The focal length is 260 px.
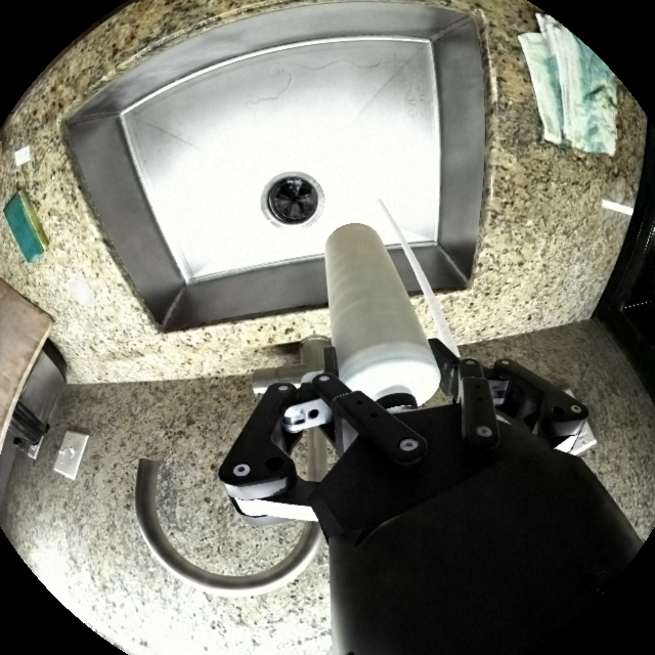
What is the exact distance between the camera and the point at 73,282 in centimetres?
29.7

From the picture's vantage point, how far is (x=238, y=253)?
474 mm

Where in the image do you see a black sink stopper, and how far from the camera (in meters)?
[289,213], 0.445 meters

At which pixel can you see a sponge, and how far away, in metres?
(41, 239), 0.224 metres

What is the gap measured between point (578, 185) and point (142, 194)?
0.714 meters

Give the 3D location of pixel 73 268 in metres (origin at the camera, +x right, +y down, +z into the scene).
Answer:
(-0.418, -0.097, 0.283)

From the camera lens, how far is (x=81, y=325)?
0.366m

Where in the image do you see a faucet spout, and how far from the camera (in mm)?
(264, 579), 163 mm

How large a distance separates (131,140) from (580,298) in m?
0.914

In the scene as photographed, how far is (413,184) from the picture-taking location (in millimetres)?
393

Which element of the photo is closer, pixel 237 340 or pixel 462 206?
pixel 462 206

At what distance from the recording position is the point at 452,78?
0.217 meters

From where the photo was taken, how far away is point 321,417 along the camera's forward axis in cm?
11.8

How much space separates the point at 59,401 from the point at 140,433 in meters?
0.429

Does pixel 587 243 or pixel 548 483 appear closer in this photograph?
pixel 548 483

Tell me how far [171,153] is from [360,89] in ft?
1.060

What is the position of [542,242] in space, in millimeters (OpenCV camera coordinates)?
(328, -130, 294)

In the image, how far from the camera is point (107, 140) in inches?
9.30

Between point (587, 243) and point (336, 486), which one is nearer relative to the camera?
point (336, 486)

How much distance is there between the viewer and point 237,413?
0.405 meters
